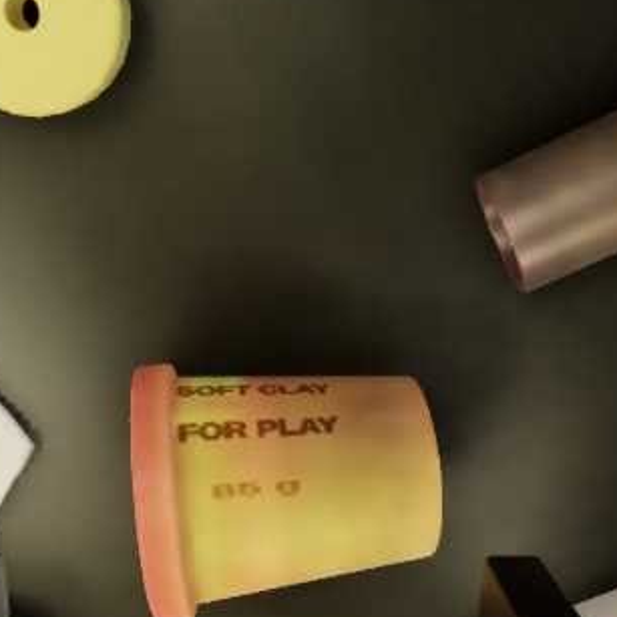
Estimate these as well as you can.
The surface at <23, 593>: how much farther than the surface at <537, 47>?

about 0.041 m

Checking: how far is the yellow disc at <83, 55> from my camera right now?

about 0.149 m

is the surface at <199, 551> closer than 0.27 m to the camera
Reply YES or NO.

YES

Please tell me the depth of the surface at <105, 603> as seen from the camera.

about 0.202 m

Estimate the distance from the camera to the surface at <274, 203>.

about 0.169 m

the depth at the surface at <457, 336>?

about 0.178 m

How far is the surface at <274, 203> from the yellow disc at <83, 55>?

about 0.046 m

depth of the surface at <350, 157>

about 0.166 m

